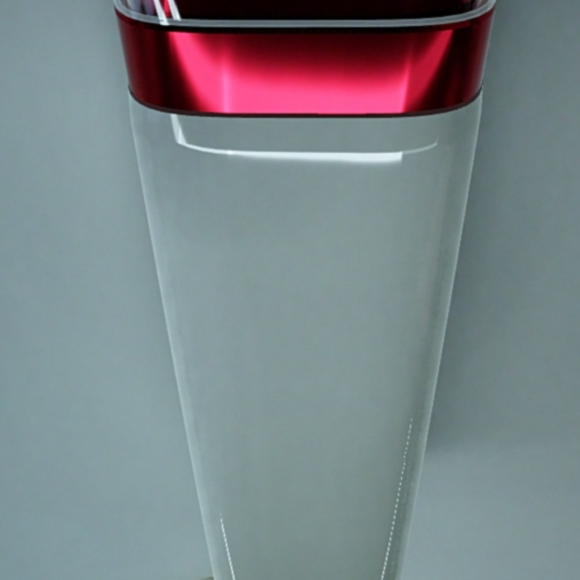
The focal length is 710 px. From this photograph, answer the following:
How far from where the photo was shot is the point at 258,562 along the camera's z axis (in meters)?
0.123

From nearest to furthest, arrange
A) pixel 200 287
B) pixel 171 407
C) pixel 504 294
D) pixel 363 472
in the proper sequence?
1. pixel 200 287
2. pixel 363 472
3. pixel 504 294
4. pixel 171 407

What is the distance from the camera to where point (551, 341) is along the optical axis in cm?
14.1

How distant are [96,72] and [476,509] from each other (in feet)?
0.457

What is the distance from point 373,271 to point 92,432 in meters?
0.109

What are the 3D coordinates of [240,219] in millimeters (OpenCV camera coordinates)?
(-5, -7, 76)

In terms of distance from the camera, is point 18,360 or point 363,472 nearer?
point 363,472

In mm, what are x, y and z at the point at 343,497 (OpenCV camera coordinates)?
(8, 32, 109)

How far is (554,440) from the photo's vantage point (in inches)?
6.37

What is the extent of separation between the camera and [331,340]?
3.42 inches

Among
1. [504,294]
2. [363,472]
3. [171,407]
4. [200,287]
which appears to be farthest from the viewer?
[171,407]

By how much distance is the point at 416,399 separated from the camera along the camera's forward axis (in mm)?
96

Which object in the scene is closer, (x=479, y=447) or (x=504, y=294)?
(x=504, y=294)

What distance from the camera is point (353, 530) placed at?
0.377 feet

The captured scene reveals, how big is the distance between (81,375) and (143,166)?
0.088 meters

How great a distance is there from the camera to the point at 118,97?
110 mm

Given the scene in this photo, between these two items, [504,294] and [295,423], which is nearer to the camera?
[295,423]

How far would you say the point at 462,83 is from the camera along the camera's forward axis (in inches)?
2.65

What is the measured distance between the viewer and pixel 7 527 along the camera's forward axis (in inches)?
7.78

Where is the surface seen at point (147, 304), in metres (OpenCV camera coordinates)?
(-0.028, 0.003, 0.138)

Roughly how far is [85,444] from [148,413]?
2.1 centimetres

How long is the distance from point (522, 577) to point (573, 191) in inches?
5.28

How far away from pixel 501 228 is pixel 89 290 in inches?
3.02
